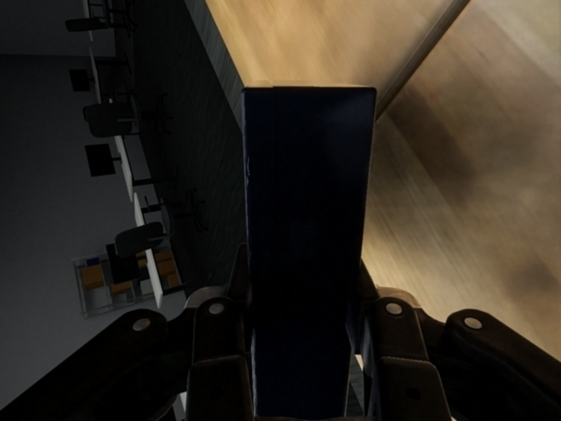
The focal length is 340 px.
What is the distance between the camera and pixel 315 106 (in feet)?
0.302

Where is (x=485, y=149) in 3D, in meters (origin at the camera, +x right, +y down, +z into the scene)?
(0.111, -0.033, 0.182)

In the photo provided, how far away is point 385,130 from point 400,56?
4.8cm

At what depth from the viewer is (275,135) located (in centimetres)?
9.5

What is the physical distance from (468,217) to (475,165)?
0.102 feet

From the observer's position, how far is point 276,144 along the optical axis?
0.096 meters

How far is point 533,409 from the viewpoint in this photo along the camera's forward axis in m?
0.070

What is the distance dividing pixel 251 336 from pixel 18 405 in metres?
0.063

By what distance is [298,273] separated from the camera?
0.366 feet

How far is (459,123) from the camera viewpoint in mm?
192

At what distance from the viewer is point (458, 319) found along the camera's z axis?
0.283 ft

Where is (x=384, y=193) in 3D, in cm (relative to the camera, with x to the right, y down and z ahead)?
(7.8, -1.3, 25.1)

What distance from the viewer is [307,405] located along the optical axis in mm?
134

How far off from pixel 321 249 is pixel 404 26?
17.9 cm

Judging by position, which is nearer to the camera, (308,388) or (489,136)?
(308,388)

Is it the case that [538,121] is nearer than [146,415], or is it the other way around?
[146,415]

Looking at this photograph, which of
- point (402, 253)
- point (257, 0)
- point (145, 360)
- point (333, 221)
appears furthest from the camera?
point (257, 0)
